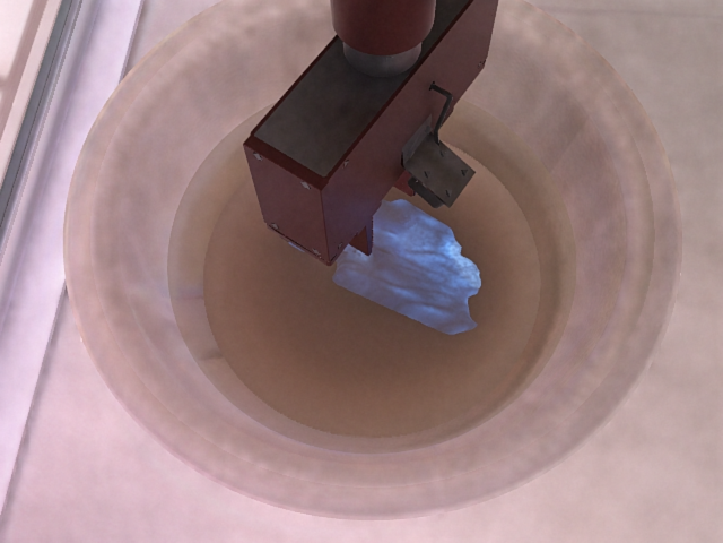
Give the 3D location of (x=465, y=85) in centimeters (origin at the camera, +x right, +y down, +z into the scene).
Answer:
(6.1, -10.8, 45.3)

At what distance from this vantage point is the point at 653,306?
1.508ft

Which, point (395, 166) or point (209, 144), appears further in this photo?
point (209, 144)

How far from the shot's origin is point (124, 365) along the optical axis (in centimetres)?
44.9

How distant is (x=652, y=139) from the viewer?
50.5cm

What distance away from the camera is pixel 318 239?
0.39 metres

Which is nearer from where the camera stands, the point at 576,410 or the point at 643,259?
the point at 576,410

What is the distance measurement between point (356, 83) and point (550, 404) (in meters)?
0.21

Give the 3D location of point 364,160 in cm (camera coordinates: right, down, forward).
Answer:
(0.1, -5.3, 36.8)

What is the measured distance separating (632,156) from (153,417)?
13.26 inches

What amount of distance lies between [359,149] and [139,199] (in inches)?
8.94

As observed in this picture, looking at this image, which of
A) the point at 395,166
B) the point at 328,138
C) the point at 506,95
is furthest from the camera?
the point at 506,95

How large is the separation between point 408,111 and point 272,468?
0.670ft

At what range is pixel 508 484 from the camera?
42.1 cm

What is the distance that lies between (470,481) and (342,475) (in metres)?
0.07

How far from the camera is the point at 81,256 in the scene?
18.79 inches

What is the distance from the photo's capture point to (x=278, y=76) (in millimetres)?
592

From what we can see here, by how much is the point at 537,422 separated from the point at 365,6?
248 mm

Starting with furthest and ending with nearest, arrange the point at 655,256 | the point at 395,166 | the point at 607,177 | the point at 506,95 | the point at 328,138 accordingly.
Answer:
the point at 506,95, the point at 607,177, the point at 655,256, the point at 395,166, the point at 328,138

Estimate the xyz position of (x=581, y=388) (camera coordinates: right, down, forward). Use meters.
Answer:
(0.125, 0.067, 0.445)

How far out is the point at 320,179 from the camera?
34.2 centimetres

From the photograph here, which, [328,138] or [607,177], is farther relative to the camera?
[607,177]

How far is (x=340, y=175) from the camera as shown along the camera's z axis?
1.154ft
